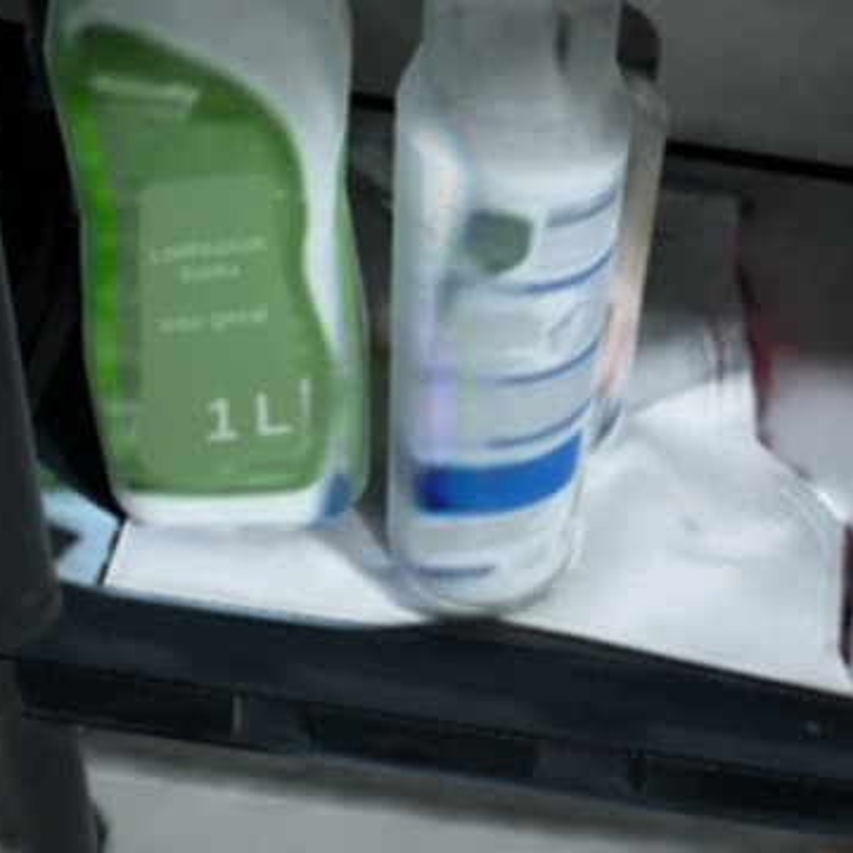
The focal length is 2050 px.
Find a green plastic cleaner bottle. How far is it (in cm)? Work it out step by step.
Pixel: (273, 335)
Edge pixels: (83, 268), (357, 252)
Apparent size = √((357 − 83)² + (268 − 252)²) = 274 px
True size ≈ 7.4 cm
Depth = focal length × true size / apparent size = 2050 × 7.4 / 274 = 55.4 cm
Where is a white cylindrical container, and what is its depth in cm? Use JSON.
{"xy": [536, 188], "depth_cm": 50.6}
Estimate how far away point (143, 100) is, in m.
0.506
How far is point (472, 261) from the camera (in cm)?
52.5
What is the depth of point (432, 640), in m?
0.635
